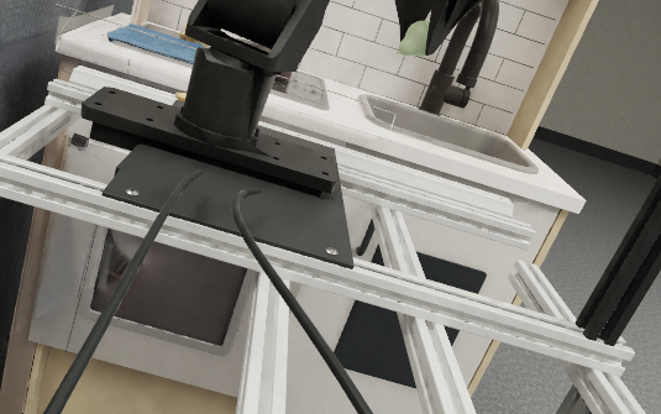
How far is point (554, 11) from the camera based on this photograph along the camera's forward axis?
1.015 metres

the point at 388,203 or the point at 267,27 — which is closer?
the point at 267,27

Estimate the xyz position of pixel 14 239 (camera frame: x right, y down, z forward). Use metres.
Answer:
(-0.524, 0.053, 1.041)

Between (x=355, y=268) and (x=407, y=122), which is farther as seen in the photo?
(x=407, y=122)

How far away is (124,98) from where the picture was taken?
512 millimetres

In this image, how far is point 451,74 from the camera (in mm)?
1007

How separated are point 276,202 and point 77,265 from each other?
48.2cm

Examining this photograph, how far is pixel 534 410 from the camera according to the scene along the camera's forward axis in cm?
159.7

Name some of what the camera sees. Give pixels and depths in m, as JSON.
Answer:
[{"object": "green pear", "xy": [415, 31], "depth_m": 0.779}]

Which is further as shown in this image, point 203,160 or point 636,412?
point 203,160

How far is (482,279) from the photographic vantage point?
87.0 cm

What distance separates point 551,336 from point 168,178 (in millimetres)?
274

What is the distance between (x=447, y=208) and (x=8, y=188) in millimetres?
379

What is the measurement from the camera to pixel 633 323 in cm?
235.6

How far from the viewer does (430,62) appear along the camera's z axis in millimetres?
1034

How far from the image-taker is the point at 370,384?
3.047 ft

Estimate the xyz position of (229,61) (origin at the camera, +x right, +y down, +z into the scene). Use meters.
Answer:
(-0.073, -0.105, 0.468)

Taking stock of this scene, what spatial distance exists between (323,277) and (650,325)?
7.546 feet
